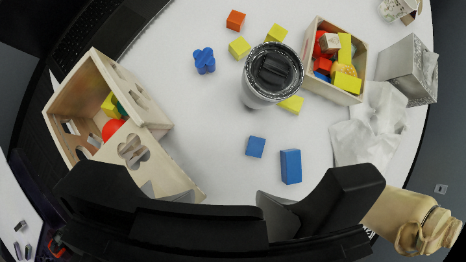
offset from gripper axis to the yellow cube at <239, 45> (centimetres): 2.0 right / 9.4 up
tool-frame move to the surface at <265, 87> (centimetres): 4.3 right / 6.3 up / 9.6 forward
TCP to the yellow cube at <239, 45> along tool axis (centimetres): 23.9
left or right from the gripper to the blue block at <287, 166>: right
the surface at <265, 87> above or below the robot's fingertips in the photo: above
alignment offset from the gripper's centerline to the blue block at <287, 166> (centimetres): 10.7 right / 8.7 down
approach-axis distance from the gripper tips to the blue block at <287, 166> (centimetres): 12.9
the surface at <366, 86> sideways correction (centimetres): 30.6 right
